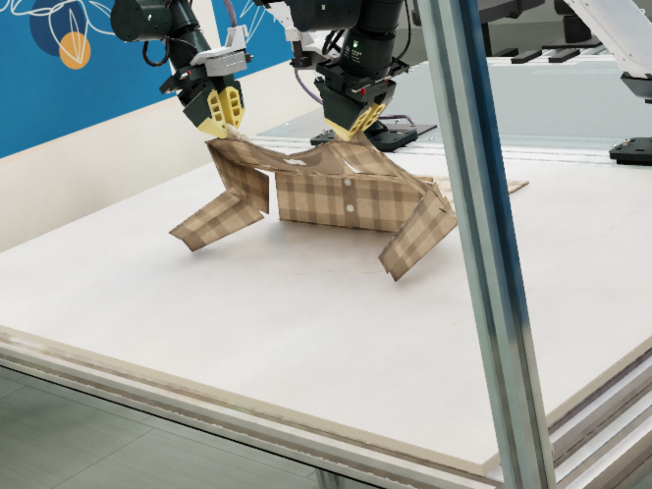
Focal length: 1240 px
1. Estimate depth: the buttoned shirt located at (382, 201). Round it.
Somewhere near 164 cm.
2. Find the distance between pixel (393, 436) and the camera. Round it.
Roughly 112 cm.
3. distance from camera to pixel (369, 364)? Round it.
Estimated at 127 cm.
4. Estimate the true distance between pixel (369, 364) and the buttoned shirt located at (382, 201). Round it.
They're about 41 cm apart.
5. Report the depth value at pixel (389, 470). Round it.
That's 110 cm.
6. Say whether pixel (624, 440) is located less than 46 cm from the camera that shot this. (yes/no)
no
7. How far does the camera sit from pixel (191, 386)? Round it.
It's 133 cm away.
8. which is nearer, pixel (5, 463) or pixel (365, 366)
The nearer one is pixel (365, 366).
